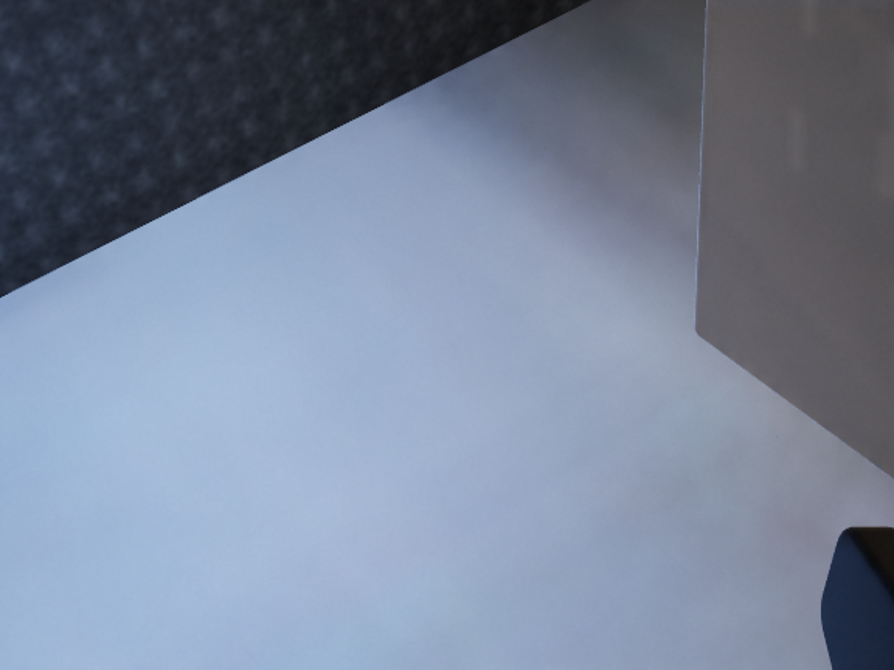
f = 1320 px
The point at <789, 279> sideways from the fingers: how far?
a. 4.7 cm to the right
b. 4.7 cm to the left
a

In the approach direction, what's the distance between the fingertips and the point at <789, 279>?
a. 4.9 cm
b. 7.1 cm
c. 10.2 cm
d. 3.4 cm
d

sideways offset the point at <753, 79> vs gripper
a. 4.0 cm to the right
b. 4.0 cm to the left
a

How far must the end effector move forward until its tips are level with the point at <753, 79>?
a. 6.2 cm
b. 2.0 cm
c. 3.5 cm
c

